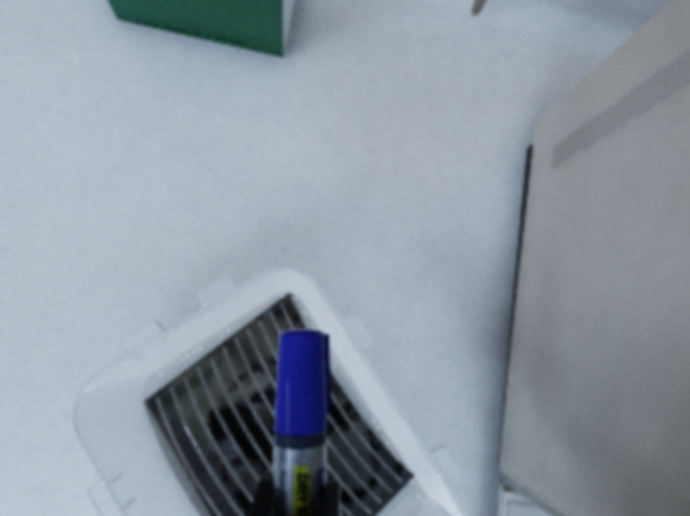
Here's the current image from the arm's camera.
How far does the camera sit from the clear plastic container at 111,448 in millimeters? 189
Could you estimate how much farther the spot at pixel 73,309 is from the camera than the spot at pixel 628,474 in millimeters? 85
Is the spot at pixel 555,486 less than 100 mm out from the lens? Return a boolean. false
